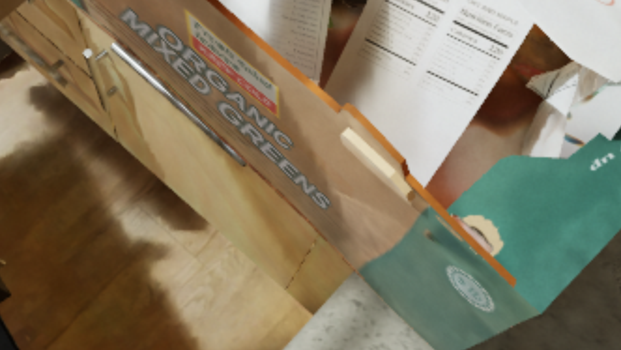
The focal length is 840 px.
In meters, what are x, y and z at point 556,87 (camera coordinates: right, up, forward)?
(0.237, 0.085, 0.793)

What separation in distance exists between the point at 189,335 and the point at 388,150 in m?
1.189

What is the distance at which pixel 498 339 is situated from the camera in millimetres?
843

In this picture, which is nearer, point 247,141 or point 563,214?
point 563,214

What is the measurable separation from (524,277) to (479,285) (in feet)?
0.171

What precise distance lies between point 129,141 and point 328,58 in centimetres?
71.8

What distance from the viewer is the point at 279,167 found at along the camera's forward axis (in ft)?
2.550

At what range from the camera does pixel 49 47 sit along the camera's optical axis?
4.548 feet

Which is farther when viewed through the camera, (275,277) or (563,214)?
(275,277)

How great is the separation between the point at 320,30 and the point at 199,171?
539mm

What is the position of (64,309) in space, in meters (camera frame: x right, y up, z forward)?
(-0.455, -0.250, 1.657)

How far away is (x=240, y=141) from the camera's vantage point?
813 millimetres

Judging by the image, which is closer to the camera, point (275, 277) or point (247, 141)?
point (247, 141)

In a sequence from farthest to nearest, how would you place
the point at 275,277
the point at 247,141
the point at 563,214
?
the point at 275,277 > the point at 247,141 > the point at 563,214

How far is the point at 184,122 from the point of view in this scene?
1.135 meters

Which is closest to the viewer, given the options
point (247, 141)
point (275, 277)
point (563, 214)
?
point (563, 214)

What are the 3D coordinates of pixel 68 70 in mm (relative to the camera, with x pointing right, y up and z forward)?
(-390, 171, 1420)

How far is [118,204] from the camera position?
5.640 feet

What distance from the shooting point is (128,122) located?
1408 millimetres

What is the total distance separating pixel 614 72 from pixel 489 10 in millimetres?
166

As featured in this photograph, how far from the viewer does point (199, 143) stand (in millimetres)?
1165

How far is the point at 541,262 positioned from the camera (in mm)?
563

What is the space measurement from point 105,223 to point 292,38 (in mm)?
997
